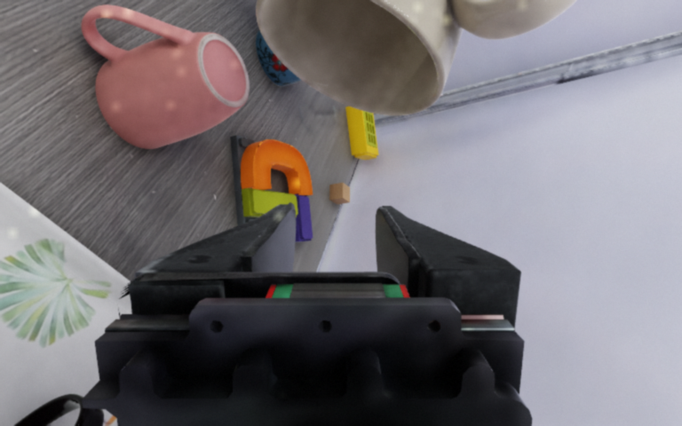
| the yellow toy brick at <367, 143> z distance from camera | 76.7 cm. |
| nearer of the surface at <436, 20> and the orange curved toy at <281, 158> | The surface at <436, 20>. |
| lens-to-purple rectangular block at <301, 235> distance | 53.1 cm. |
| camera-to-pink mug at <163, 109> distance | 30.6 cm. |
